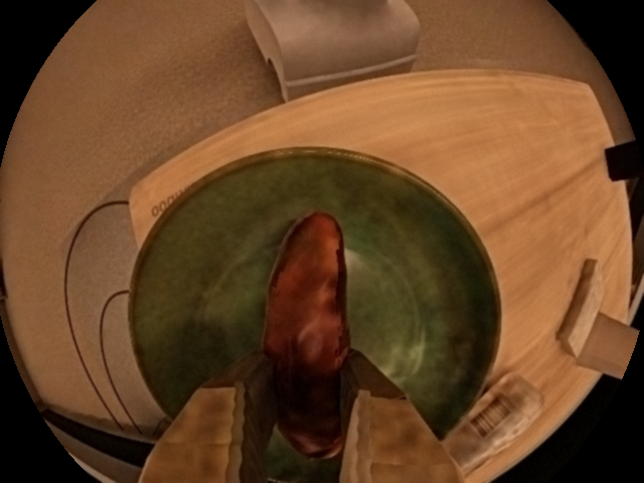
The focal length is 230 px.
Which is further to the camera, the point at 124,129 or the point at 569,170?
the point at 124,129

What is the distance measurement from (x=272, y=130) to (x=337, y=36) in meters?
0.383

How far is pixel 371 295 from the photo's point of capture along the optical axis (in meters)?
0.136

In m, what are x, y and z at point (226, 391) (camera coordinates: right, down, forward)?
(-0.030, 0.048, 0.057)

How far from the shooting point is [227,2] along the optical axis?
0.575 meters

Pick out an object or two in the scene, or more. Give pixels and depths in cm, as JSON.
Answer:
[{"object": "white rectangular block", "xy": [565, 324], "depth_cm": 14.3}]

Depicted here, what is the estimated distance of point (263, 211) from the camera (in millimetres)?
120

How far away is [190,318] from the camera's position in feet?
0.410

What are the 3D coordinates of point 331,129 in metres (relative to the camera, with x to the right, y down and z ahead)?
(0.007, -0.079, 0.146)

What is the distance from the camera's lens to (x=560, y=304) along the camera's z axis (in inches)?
5.88

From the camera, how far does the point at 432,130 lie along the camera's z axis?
0.146 meters

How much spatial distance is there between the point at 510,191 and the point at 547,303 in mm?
132

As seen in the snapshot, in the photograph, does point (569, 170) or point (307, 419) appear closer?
point (307, 419)

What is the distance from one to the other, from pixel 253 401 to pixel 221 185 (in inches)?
3.40

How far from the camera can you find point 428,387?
11.9 cm

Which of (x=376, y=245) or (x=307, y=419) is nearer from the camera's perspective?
(x=307, y=419)

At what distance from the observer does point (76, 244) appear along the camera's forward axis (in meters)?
0.600

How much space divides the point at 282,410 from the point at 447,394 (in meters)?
0.101
